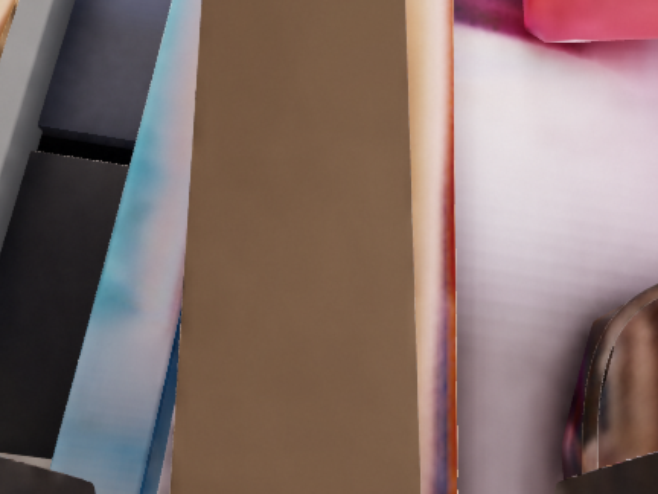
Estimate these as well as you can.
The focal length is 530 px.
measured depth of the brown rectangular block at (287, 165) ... 131 mm.
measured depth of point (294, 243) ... 127 mm.
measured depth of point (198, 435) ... 116 mm.
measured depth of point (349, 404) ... 120 mm.
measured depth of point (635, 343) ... 145 mm.
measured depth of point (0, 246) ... 398 mm.
